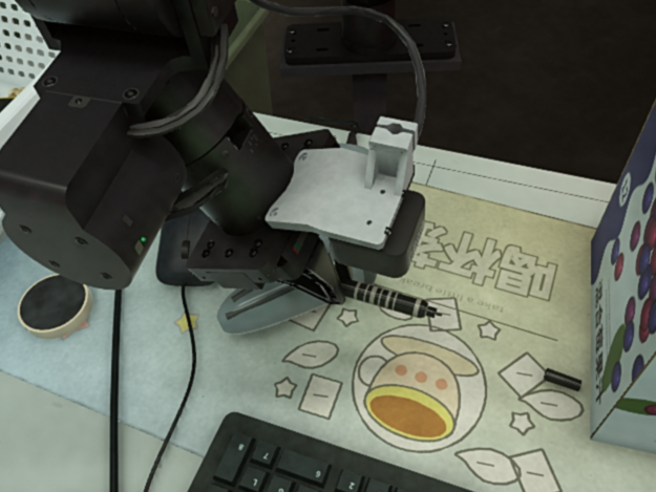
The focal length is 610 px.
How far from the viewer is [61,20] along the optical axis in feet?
0.828

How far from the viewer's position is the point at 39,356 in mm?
501

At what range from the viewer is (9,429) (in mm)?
466

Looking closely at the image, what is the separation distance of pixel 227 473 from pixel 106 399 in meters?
0.126

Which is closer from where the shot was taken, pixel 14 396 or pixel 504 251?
pixel 14 396

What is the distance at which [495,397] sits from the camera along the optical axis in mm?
456

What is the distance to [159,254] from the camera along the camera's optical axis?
53.0 centimetres

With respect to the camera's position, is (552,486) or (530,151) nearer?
(552,486)

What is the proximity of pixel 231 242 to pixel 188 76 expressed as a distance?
0.099 metres

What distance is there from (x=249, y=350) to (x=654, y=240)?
11.85 inches

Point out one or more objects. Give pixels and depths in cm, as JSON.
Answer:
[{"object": "black pen", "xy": [375, 297], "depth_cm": 40.5}, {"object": "small black disc", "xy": [51, 313], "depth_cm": 51.0}, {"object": "black cable", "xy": [113, 449], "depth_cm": 44.2}]

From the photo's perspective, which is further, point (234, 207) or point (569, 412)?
point (569, 412)

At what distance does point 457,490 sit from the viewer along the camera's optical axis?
15.90 inches

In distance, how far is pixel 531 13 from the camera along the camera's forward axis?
6.690 feet

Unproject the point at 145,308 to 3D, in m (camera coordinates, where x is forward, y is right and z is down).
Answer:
(0.523, -0.156, 0.054)

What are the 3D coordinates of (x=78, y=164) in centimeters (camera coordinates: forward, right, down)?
(22.5, -9.2, -3.0)

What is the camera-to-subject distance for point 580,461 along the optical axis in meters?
0.424

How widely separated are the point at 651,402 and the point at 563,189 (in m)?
0.258
